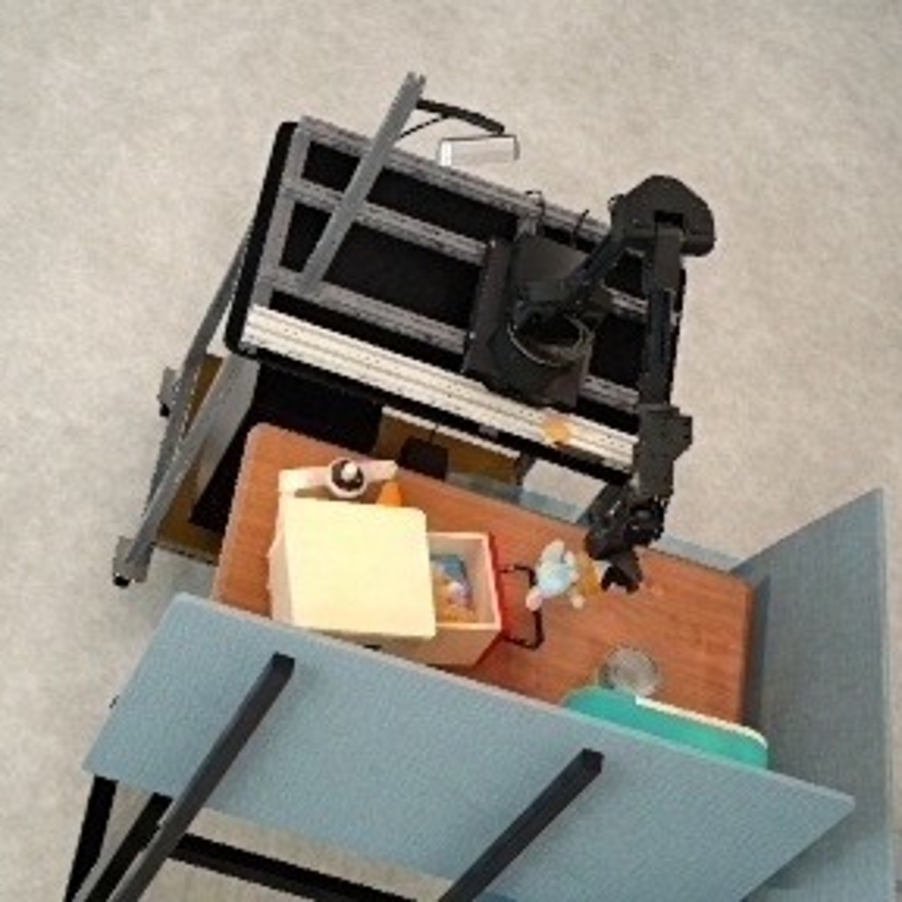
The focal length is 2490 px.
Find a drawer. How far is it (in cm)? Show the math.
Position in the image: (487, 631)
Opposite edges: (477, 532), (477, 663)
Apparent size = 663 - 532 = 131 px
Real size ≈ 13.8 cm
Depth = focal length · real size / apparent size = 2490 · 13.8 / 131 = 262.3 cm
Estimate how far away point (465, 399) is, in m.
2.79
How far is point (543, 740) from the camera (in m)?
2.36
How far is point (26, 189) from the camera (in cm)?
360.7
